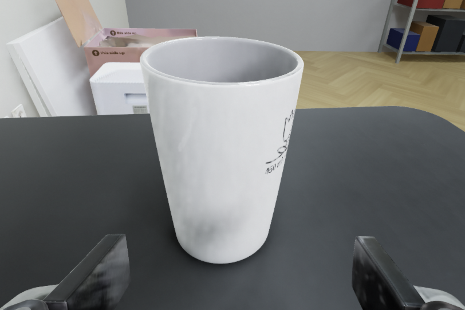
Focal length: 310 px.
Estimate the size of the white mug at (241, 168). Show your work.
Real span ≈ 14.1 cm
Edges: (216, 36), (257, 249)
Span in pixels = √((257 - 216)² + (249 - 36)²) = 217 px
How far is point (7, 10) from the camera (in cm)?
121.5
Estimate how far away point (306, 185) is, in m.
0.277
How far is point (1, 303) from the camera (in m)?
0.175
